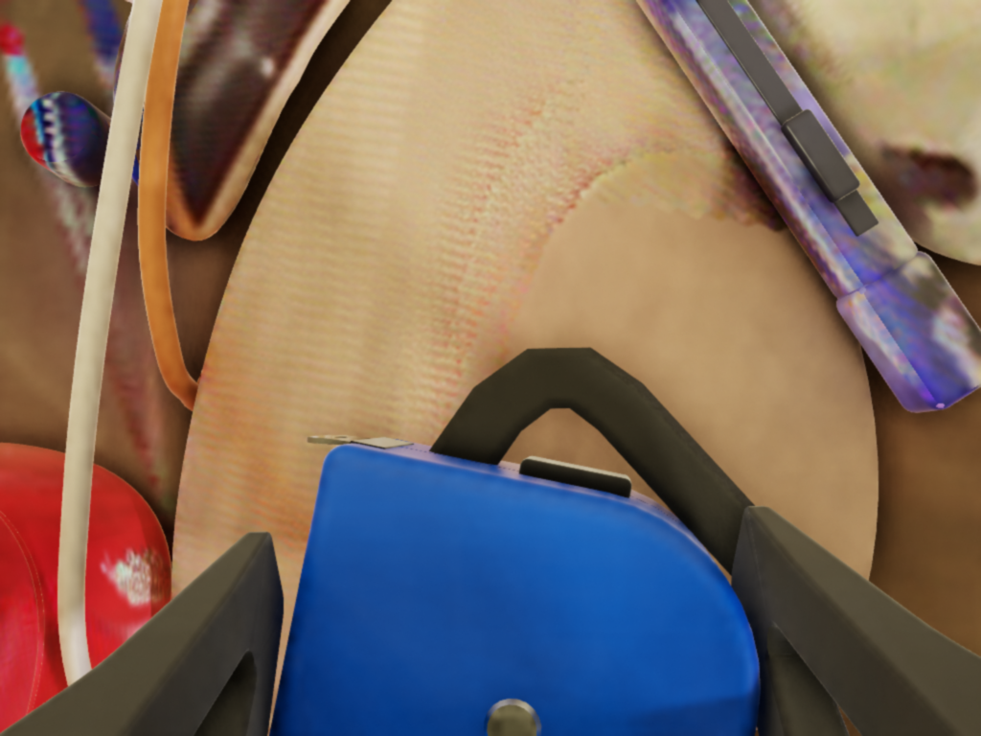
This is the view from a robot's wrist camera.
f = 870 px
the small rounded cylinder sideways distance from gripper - 9 cm to the left
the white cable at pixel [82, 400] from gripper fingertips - 6 cm
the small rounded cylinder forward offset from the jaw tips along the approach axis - 10 cm
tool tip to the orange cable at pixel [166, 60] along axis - 7 cm
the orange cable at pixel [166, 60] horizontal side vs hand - Left
